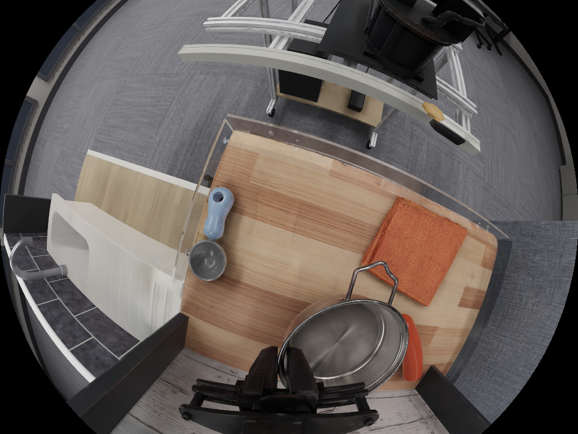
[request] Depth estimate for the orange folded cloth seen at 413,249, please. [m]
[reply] Roughly 0.172 metres
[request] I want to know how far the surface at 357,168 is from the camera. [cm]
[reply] Roughly 18.4 centimetres
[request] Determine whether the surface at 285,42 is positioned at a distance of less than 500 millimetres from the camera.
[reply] Yes
